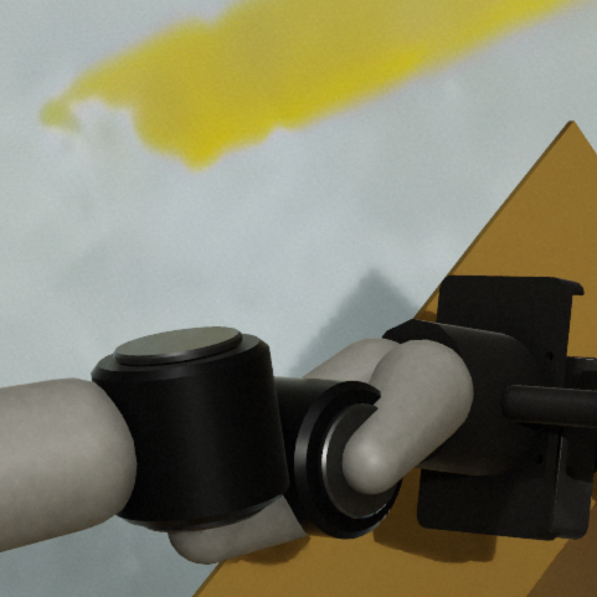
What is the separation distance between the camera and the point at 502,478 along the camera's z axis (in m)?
1.13

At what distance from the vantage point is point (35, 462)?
984 millimetres

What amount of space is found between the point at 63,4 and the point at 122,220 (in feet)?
0.59

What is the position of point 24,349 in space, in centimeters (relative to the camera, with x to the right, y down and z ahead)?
(-16.9, 3.1, 178.1)

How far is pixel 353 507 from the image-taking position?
3.433ft

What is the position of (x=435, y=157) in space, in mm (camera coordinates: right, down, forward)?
(86, -89, 1832)

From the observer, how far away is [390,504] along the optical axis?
1066 mm

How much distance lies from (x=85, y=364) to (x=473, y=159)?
0.913 ft

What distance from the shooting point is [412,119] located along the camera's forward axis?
6.067 ft

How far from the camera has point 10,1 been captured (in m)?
1.93

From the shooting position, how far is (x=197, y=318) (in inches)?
70.18

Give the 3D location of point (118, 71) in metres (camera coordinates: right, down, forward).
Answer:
(-0.117, -0.147, 1.890)

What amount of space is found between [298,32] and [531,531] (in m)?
0.83

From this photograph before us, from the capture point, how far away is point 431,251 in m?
1.79

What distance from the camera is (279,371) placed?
5.764 feet
